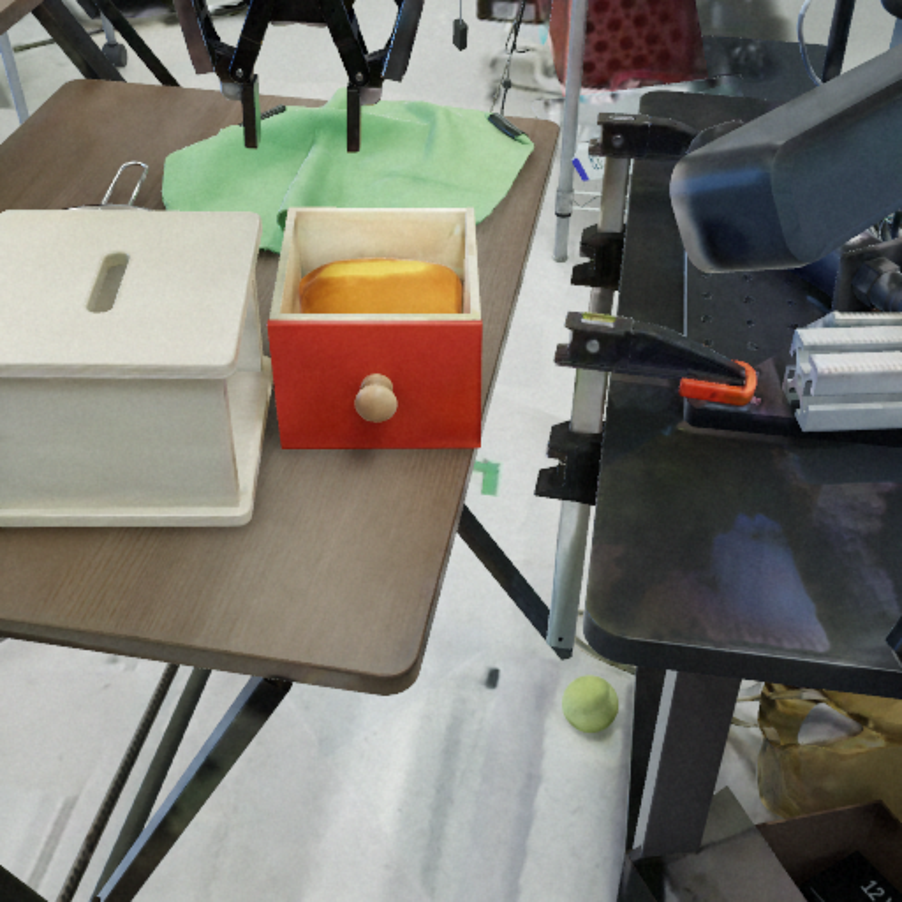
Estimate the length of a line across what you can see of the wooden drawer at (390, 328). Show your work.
True size: about 11.5 cm
Endpoints: (267, 328), (482, 328)
Size in the image = 482 - 267 = 215 px
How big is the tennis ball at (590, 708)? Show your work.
True size: about 6.4 cm
Endpoints: (590, 675), (590, 732)
Size in the image = 732 - 675 = 57 px
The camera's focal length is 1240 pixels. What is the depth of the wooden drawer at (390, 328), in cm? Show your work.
Depth = focal length * true size / size in the image = 1240 * 11.5 / 215 = 66.3 cm
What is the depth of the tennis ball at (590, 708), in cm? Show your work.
Depth = focal length * true size / size in the image = 1240 * 6.4 / 57 = 139.2 cm
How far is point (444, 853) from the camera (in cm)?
130.6
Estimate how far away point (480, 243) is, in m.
0.905
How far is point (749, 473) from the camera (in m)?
0.643
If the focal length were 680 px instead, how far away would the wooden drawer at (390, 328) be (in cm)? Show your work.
Depth = focal length * true size / size in the image = 680 * 11.5 / 215 = 36.4 cm
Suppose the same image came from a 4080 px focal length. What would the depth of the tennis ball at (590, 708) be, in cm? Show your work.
Depth = focal length * true size / size in the image = 4080 * 6.4 / 57 = 458.1 cm
